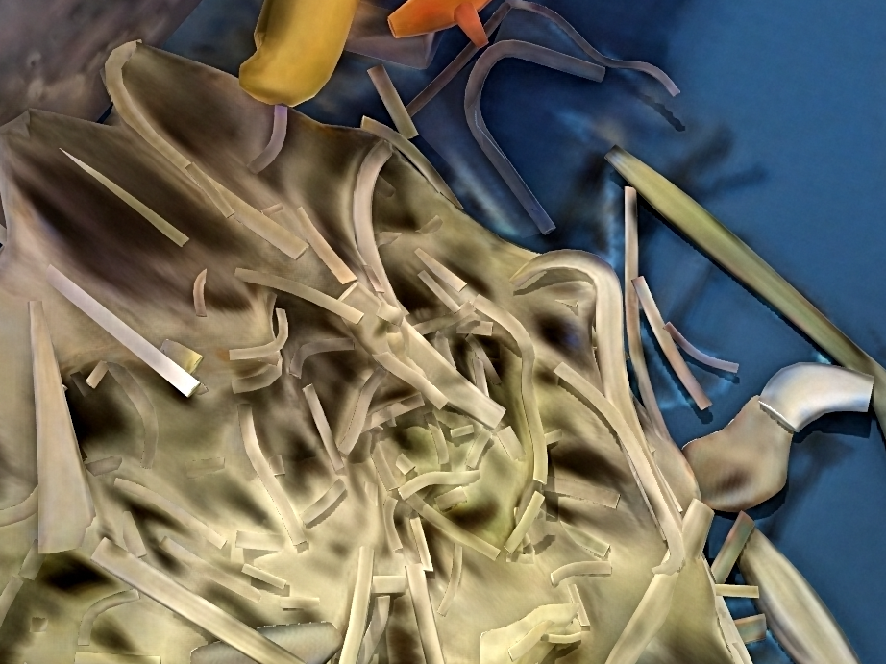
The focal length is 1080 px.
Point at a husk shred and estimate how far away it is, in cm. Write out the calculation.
Position in the image: (784, 401)
Edges: (763, 407), (871, 375)
Span in pixels = √((871 − 763)² + (407 − 375)²) = 113 px
True span ≈ 3.4 cm
Depth = focal length × true span / span in pixels = 1080 × 3.4 / 113 = 32.5 cm
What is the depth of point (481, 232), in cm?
33.8
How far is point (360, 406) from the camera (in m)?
0.298
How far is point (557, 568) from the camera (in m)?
0.304
